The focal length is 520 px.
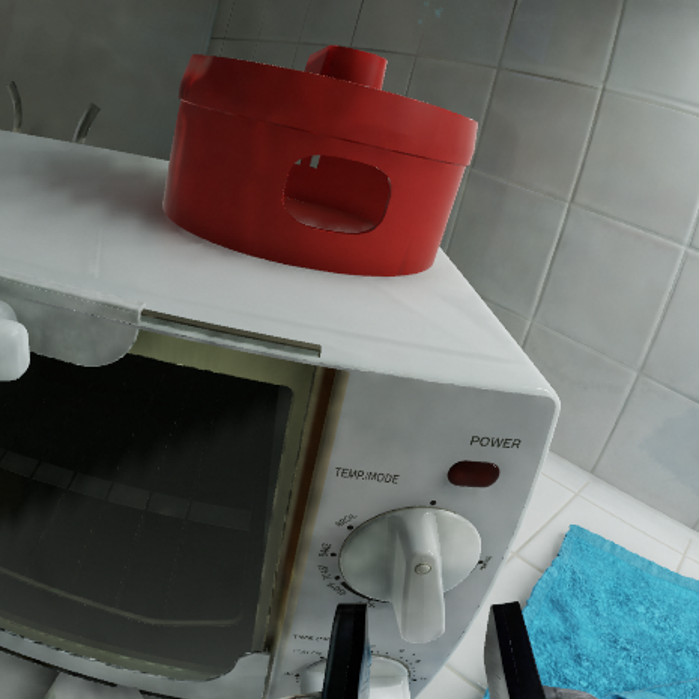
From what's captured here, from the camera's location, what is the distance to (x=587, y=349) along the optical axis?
0.422m

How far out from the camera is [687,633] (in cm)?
26.8

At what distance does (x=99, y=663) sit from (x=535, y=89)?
0.509m

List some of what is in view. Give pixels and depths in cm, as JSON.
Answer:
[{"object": "red round container", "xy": [266, 130], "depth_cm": 14.8}]

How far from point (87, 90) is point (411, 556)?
0.864 metres

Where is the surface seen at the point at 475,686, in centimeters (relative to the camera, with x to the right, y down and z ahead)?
(6.1, 18.5, 23.9)

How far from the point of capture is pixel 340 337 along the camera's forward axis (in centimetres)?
12.7

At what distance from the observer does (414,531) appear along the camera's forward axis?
0.413 ft

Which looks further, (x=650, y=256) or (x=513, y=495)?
(x=650, y=256)

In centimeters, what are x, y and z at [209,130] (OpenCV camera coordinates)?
(-4.7, -7.0, 15.7)

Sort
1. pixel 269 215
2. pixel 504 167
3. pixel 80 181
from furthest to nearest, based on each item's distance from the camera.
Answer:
pixel 504 167 > pixel 80 181 > pixel 269 215

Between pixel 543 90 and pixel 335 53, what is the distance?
0.330 meters

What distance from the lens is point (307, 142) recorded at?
0.487 ft

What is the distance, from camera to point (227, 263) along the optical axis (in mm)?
155

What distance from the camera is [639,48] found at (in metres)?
0.331

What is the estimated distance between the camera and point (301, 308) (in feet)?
0.450

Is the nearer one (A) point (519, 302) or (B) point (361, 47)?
(A) point (519, 302)

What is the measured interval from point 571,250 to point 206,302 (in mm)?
375
